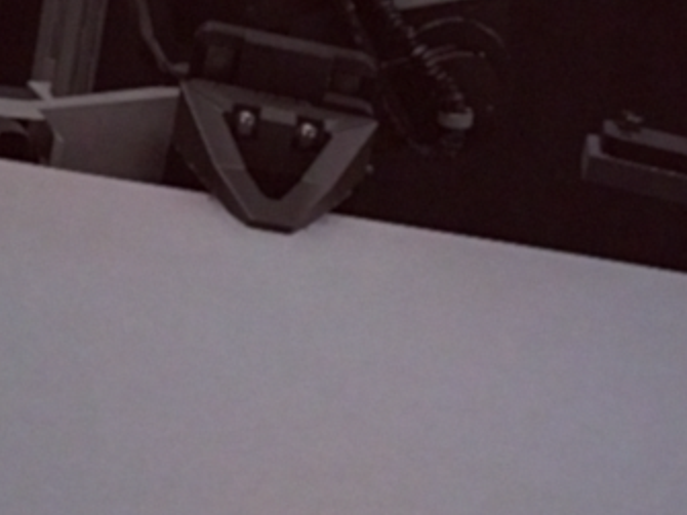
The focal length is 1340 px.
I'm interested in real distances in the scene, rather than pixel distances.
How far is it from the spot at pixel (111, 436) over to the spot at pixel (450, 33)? 34.9 cm
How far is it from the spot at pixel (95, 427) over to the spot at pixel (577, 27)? 211.2 cm
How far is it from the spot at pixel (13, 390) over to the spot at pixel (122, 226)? 13.2 cm
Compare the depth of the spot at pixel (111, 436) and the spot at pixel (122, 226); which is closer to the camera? the spot at pixel (111, 436)
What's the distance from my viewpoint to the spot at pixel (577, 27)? 225.8 cm
